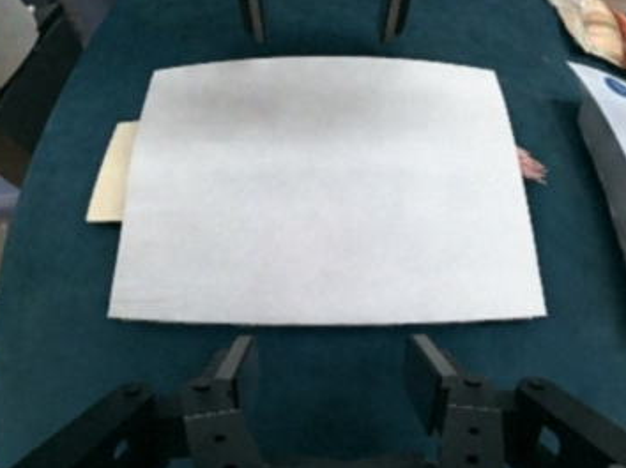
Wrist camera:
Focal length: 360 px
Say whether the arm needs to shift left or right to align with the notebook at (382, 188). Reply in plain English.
Easy: right.
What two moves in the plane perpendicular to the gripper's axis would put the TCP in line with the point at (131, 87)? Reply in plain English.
The sideways and vertical offset from the gripper's axis to the point at (131, 87) is 13.4 centimetres to the left and 14.5 centimetres up.
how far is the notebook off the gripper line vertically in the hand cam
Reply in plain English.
6.6 centimetres up in the wrist view.
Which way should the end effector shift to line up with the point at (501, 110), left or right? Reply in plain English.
Looks like right.
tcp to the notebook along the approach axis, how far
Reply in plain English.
About 4.6 centimetres, forward only.
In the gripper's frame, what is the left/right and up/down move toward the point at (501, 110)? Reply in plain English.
Shift 10.1 centimetres to the right and 11.7 centimetres up.
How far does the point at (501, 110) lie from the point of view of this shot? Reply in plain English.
17.4 centimetres.
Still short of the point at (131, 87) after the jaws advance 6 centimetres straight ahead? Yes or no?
Yes
